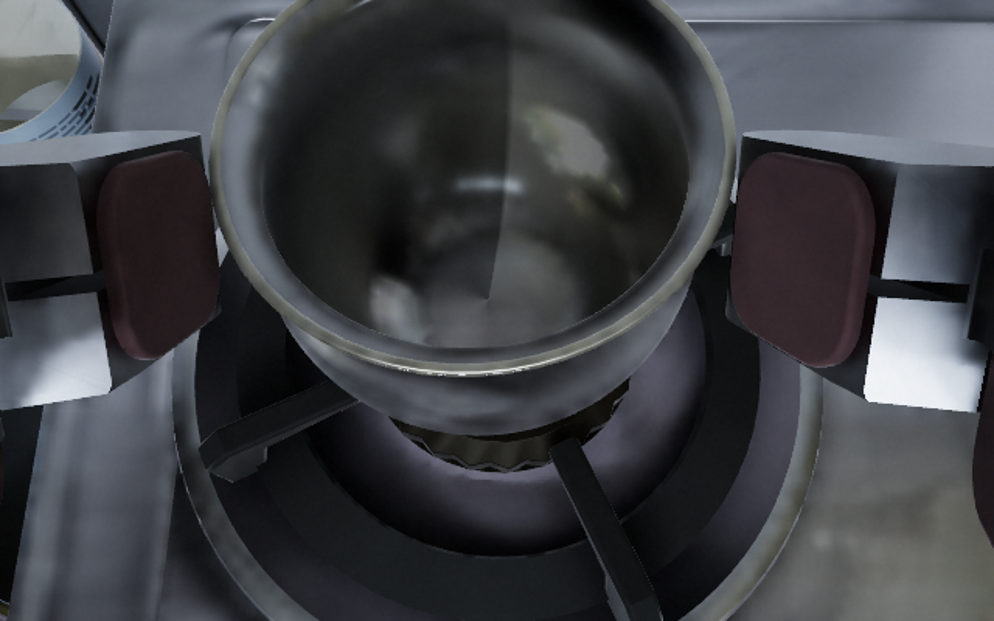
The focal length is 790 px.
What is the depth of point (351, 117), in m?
0.192
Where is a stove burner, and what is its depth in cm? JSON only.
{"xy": [575, 575], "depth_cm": 22.6}
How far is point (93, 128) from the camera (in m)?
0.289
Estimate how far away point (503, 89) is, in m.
0.200
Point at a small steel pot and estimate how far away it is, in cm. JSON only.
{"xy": [581, 163], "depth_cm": 20.7}
